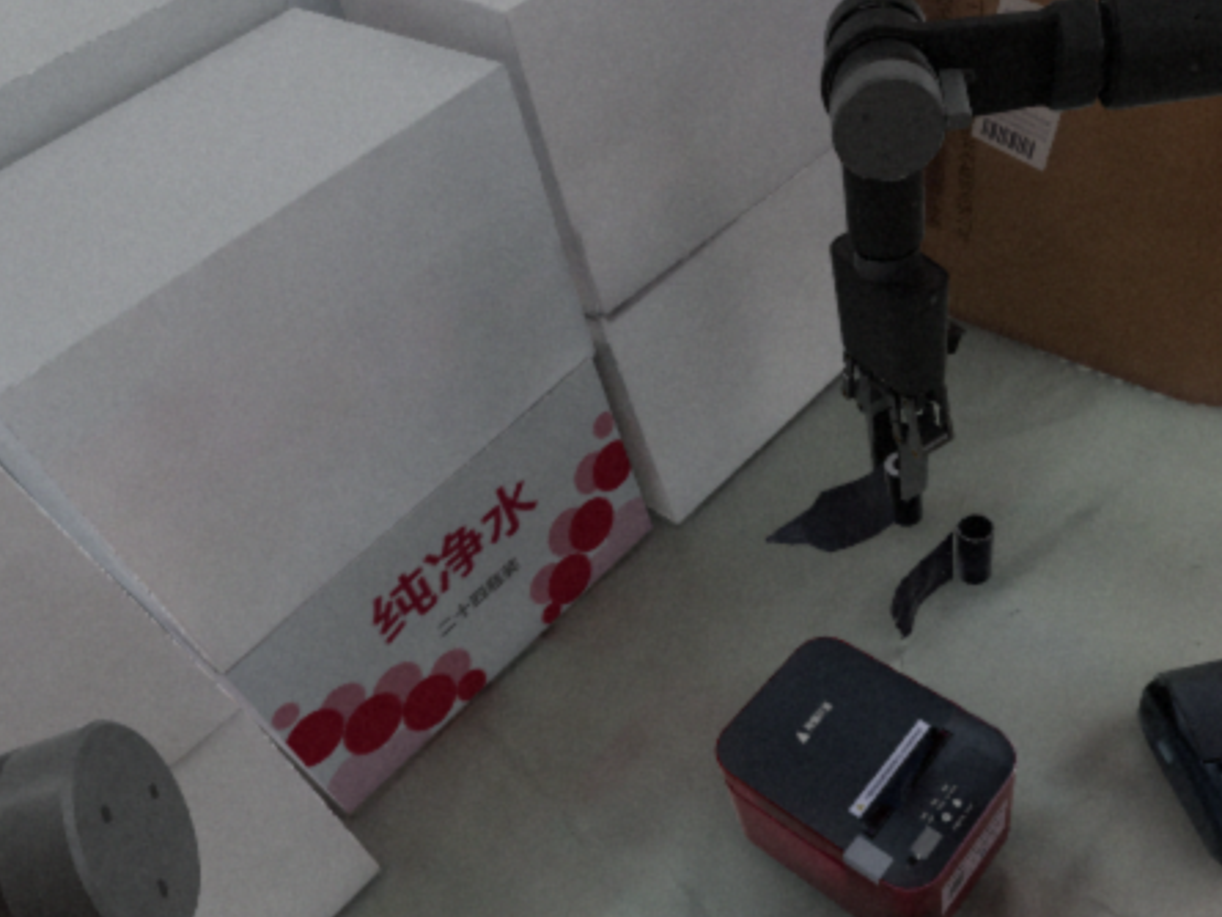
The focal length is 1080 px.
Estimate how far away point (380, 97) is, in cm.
64.1
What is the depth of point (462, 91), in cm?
63.0
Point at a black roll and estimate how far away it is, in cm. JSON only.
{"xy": [869, 506], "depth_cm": 85.0}
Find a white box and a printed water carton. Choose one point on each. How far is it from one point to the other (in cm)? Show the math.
White box: pixel (281, 393), depth: about 61.5 cm
Printed water carton: pixel (462, 597), depth: about 80.2 cm
Gap in the image plane: about 13.9 cm
Depth gap = 80.2 - 61.5 = 18.7 cm
Distance = sqrt(gap in the image plane^2 + depth gap^2) = sqrt(13.9^2 + 18.7^2) = 23.3 cm
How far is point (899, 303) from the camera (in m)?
0.67
